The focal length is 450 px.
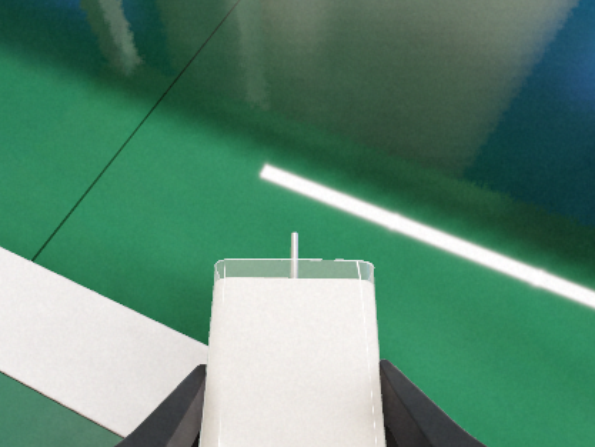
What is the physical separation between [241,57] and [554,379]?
8.30 inches

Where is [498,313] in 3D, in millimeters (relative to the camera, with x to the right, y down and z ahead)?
(81, 37, 183)

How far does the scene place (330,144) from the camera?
0.722 ft

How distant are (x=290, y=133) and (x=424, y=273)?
93 mm

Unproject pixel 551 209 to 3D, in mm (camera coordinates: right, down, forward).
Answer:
(115, -6, 206)

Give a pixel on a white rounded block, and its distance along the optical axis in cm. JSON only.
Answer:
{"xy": [294, 369], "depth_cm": 9.8}

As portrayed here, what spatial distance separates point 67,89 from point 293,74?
0.387 ft

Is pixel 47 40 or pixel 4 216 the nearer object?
pixel 4 216

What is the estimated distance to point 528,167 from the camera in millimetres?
217

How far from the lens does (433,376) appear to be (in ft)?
0.558

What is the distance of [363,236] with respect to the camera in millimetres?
197

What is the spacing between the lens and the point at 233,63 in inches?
9.60

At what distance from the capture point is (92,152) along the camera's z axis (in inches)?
8.43

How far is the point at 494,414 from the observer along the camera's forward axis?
16.4cm

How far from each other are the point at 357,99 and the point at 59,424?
195 mm

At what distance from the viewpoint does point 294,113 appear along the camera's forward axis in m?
0.229
